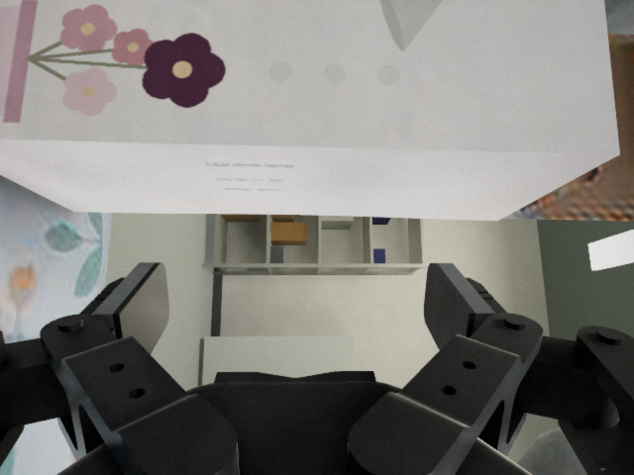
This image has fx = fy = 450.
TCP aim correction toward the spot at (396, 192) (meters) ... 0.038 to the right / 0.025 up
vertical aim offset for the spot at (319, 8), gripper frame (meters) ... 0.086 up
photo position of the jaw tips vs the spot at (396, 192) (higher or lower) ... lower
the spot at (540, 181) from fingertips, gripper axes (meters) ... 0.084 to the right / 0.033 up / 0.009 forward
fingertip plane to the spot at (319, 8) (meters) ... 0.009
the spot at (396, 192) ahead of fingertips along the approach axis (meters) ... 0.025
